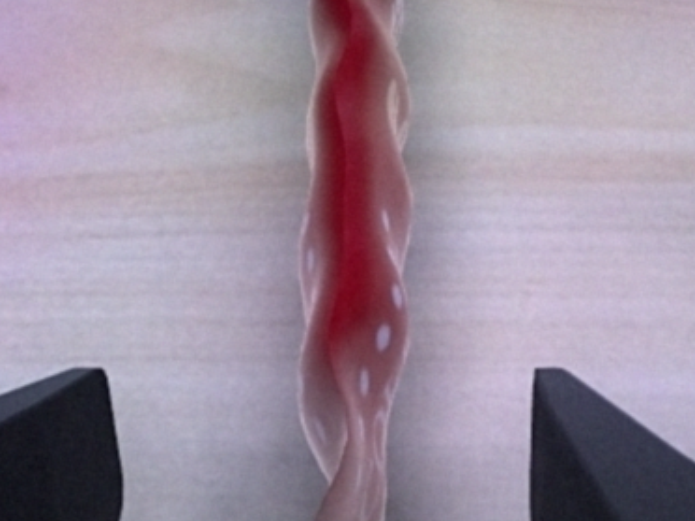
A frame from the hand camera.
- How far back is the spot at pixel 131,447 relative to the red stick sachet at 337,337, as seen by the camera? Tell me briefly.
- 3.1 cm, approximately.
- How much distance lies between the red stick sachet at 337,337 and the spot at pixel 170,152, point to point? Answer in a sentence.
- I get 7.0 cm.
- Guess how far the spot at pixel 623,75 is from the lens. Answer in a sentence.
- It's roughly 17.3 cm from the lens.
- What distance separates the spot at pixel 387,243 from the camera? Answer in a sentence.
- Its depth is about 12.0 cm.
